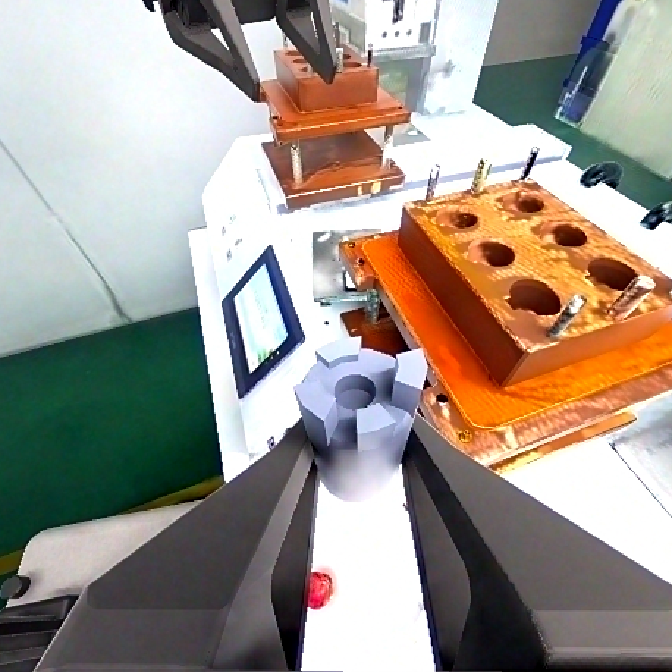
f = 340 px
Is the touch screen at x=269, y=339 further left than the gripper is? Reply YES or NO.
YES
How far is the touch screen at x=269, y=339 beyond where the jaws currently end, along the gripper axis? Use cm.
32.3 centimeters.
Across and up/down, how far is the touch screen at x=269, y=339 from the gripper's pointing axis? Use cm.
11.1 centimeters left and 13.9 centimeters down.
